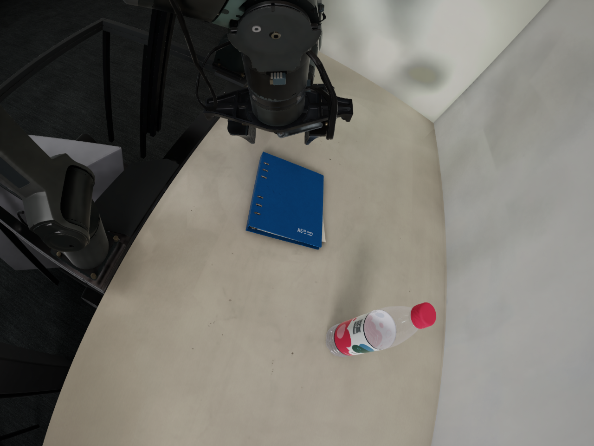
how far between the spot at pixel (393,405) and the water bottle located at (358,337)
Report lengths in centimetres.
approx. 22.7 centimeters
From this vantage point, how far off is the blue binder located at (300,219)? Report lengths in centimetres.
approx. 59.0 centimeters
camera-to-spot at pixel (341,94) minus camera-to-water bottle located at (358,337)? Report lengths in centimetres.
approx. 51.3 centimeters
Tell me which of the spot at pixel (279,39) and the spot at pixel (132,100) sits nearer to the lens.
the spot at pixel (279,39)
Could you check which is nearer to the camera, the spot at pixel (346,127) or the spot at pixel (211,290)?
the spot at pixel (211,290)
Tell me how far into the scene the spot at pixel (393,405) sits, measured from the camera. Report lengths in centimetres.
approx. 48.7 centimeters
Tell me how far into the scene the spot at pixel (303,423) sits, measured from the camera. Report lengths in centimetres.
approx. 41.6 centimeters
